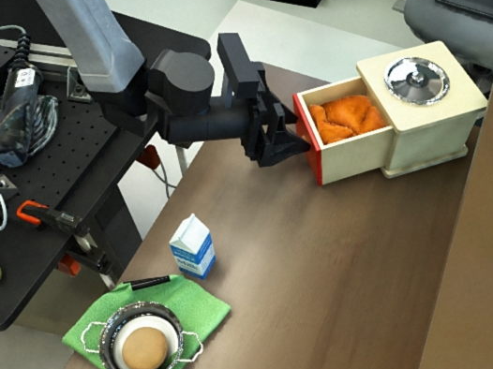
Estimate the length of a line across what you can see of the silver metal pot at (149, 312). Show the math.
Actual size ~ 10.0 cm
Edges: (102, 361), (180, 322)
Size in pixels = sqrt((180 - 102)**2 + (361 - 322)**2) = 87 px
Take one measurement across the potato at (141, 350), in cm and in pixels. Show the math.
Actual size ~ 5.4 cm
Edges: (121, 350), (167, 350)
Size in pixels = 167 - 121 = 46 px
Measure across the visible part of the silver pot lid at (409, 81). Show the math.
Actual size ~ 9.9 cm
Edges: (383, 81), (449, 81)
Size in pixels = 449 - 383 = 66 px
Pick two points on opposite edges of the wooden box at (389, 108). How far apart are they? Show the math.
Actual size ~ 18.3 cm
Edges: (374, 57), (408, 172)
Size in pixels = sqrt((408 - 374)**2 + (172 - 57)**2) = 120 px
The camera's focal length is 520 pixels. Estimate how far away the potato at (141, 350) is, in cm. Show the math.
Depth = focal length * actual size / size in pixels = 520 * 5.4 / 46 = 61.0 cm
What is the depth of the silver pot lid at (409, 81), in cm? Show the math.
Depth = focal length * actual size / size in pixels = 520 * 9.9 / 66 = 78.0 cm
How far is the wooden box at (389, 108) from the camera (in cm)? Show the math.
Depth = focal length * actual size / size in pixels = 520 * 18.3 / 120 = 79.3 cm
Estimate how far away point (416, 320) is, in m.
0.699
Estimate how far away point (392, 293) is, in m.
0.717
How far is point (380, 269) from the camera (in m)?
0.736
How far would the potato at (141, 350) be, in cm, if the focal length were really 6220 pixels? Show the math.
Depth = focal length * actual size / size in pixels = 6220 * 5.4 / 46 = 730.2 cm
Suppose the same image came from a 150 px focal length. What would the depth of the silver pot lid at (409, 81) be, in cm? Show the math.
Depth = focal length * actual size / size in pixels = 150 * 9.9 / 66 = 22.5 cm
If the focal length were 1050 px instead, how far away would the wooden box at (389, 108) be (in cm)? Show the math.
Depth = focal length * actual size / size in pixels = 1050 * 18.3 / 120 = 160.1 cm
